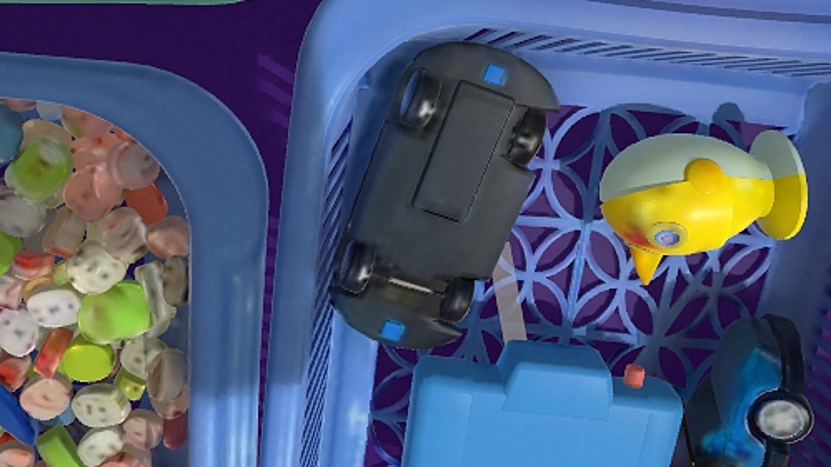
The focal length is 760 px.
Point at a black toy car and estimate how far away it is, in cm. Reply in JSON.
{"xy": [440, 164], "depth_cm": 15.3}
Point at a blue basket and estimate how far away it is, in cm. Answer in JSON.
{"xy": [768, 34], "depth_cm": 12.1}
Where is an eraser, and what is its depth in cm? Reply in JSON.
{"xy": [17, 342], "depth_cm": 17.4}
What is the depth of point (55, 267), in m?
0.169
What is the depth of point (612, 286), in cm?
17.9
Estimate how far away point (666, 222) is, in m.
0.149
